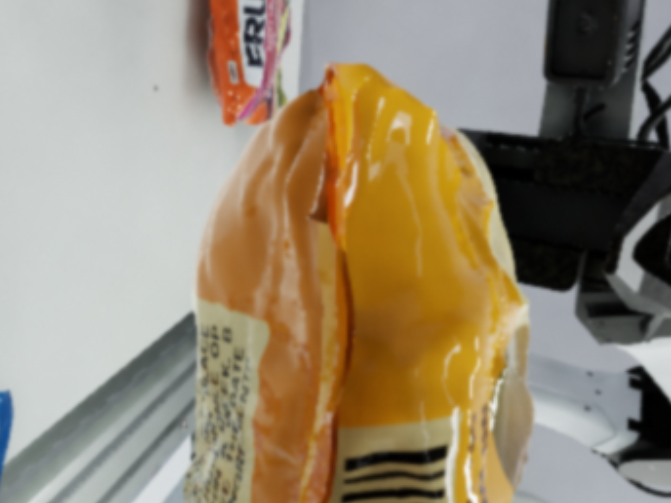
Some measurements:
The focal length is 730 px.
Compare the surface at (65,0) with the surface at (465,98): which one is closer to the camera?
The surface at (65,0)
Which is more close to camera, the surface at (496,466) or the surface at (10,73)?
The surface at (496,466)
Distance from camera: which is greater, the surface at (435,396) or the surface at (646,470)?
The surface at (646,470)
How much distance lies between the surface at (435,396) and the surface at (646,470), point to point?
0.631 m
Along the viewing direction, how far away is the surface at (521,106)?
0.783 m
I want to know how far the surface at (496,466) is from the surface at (65,0).
0.307 m
